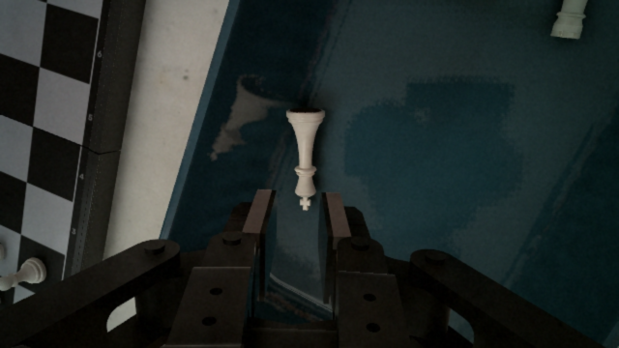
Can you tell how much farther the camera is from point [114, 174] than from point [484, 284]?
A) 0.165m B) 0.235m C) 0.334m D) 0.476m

A

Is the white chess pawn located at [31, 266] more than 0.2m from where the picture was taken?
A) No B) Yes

B

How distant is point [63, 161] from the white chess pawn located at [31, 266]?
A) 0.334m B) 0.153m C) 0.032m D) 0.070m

D

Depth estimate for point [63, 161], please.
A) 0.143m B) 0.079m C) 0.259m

C

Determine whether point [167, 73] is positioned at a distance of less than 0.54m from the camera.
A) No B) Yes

B

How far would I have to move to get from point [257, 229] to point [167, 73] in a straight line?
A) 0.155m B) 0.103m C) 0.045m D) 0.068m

A

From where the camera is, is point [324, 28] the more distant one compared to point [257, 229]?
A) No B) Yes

B

